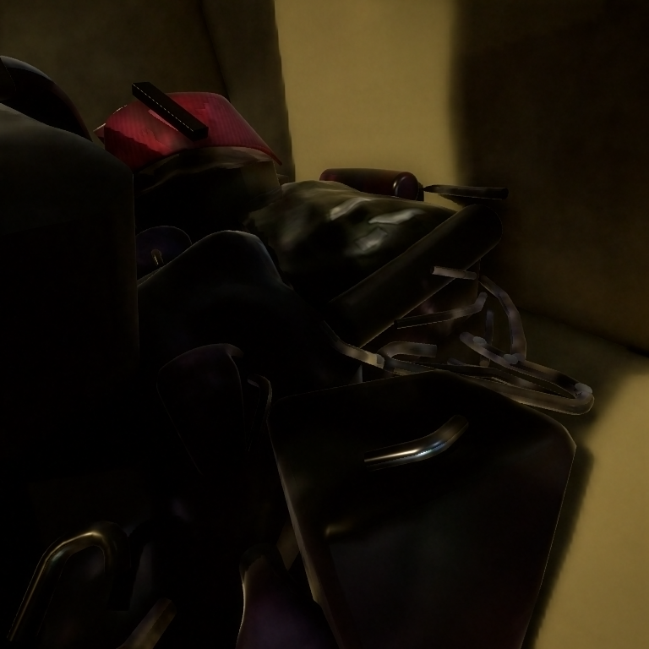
Give me the direct distance from the bent metal wires @ 553,399 to the curved red band @ 151,125. (Unit: centimetres) ~12.7 cm
Order the surface at 425,193 and the curved red band @ 151,125 by distance to the camera: which is closest? The curved red band @ 151,125 is nearer the lens.
How far is the surface at 411,322 to the surface at 425,193 (centimetres)? Estimated: 7.0 cm.
